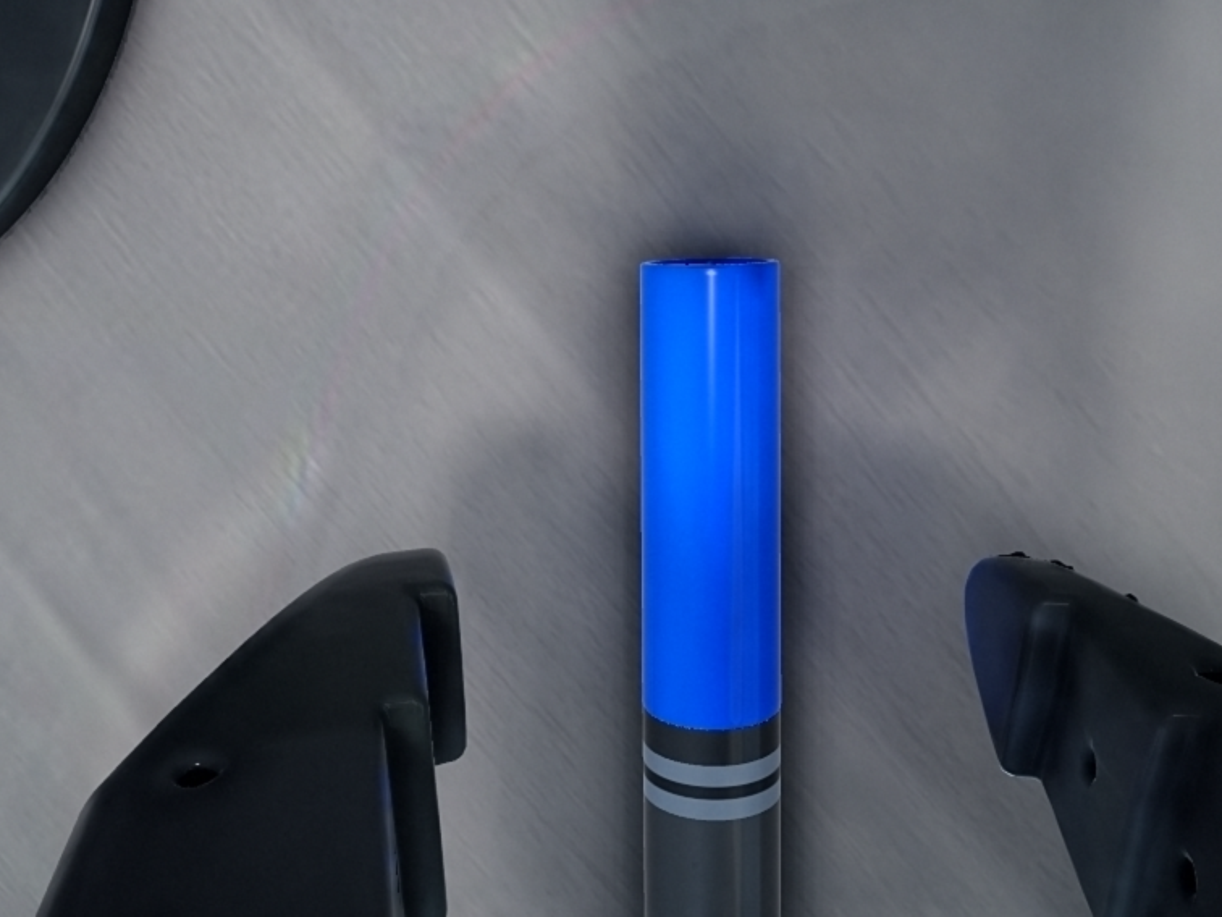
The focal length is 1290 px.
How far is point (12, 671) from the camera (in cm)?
16.4
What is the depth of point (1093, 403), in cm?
12.6
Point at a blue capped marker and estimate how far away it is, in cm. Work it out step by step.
Pixel: (737, 832)
Opposite edges: (643, 811), (780, 811)
Apparent size = 780 - 643 = 137 px
True size ≈ 1.4 cm
Distance = focal length × true size / apparent size = 1290 × 1.4 / 137 = 13.2 cm
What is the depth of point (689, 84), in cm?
12.9
